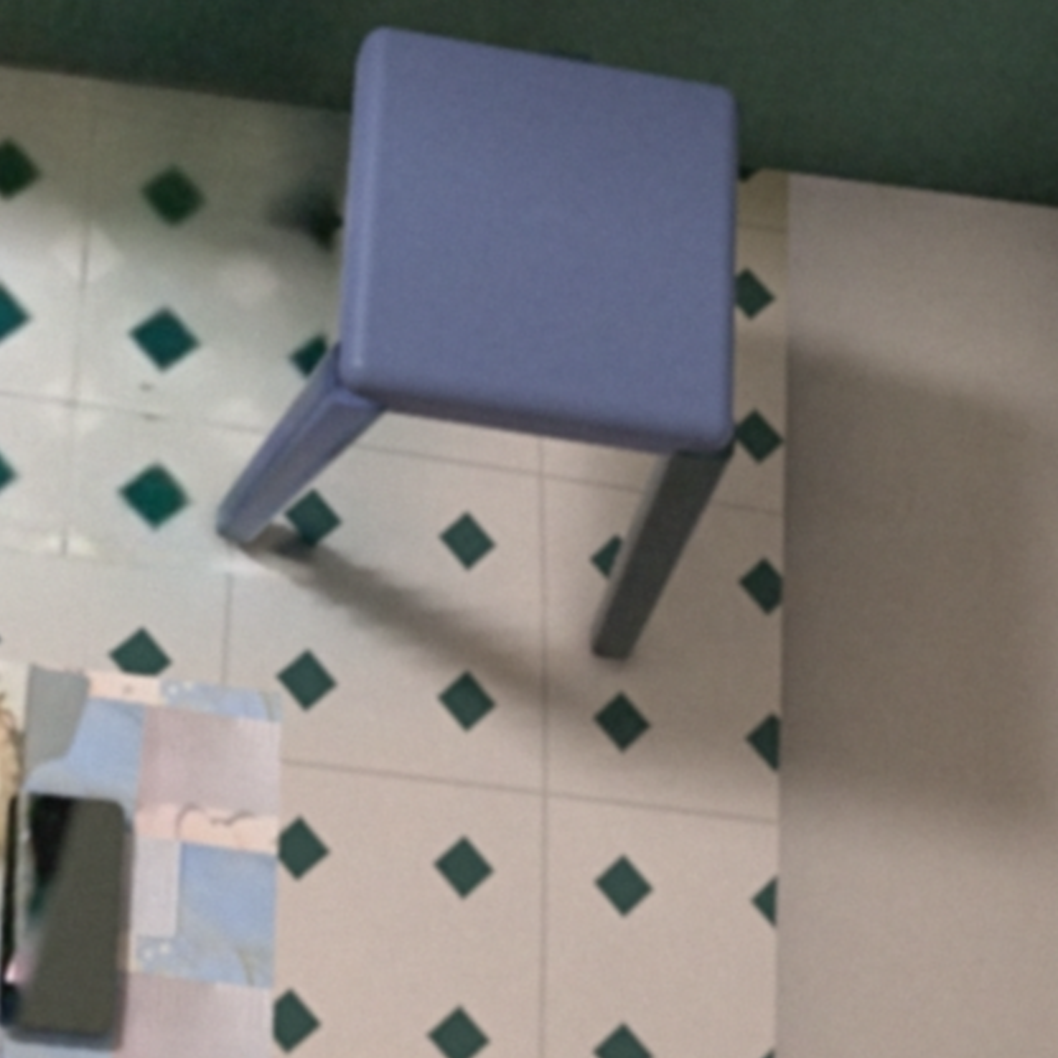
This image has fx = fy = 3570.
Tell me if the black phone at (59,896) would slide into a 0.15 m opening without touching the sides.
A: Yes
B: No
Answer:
A
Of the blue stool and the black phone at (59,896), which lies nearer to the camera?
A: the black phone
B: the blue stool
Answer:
A
